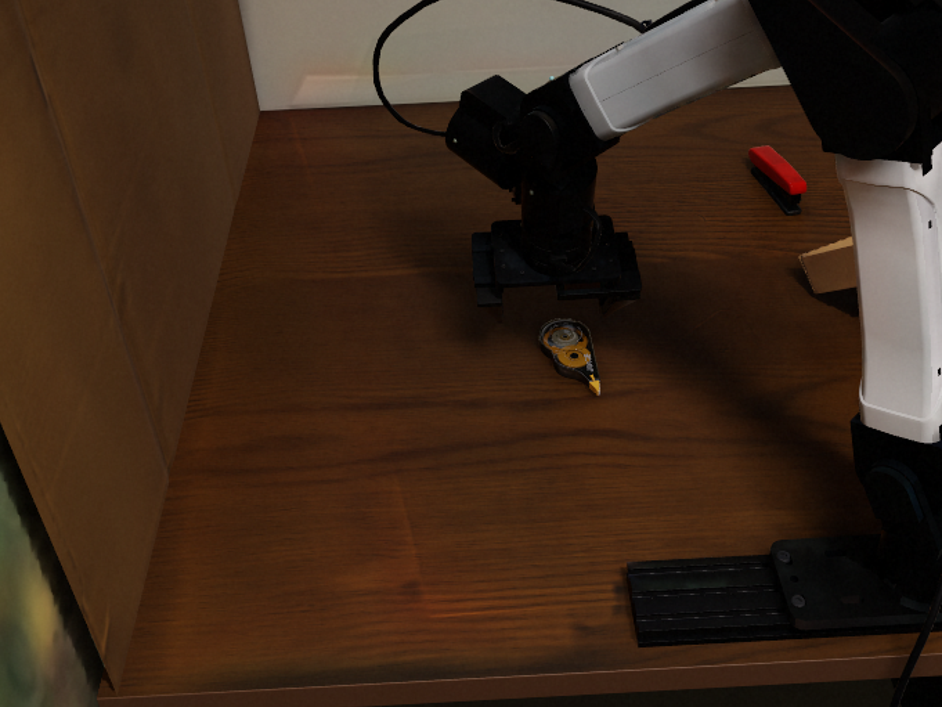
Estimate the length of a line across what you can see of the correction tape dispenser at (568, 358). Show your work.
Real size ≈ 3.9 cm
Opposite edges: (551, 362), (594, 353)
Size in the image = √((594 - 551)² + (362 - 353)²) = 44 px
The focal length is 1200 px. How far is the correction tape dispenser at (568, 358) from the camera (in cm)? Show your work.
Depth = focal length × real size / size in the image = 1200 × 3.9 / 44 = 106.4 cm
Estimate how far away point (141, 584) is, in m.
0.887
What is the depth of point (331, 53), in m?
1.437
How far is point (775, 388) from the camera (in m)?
1.046
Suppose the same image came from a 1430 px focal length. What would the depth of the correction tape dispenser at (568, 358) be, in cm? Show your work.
Depth = focal length × real size / size in the image = 1430 × 3.9 / 44 = 126.8 cm
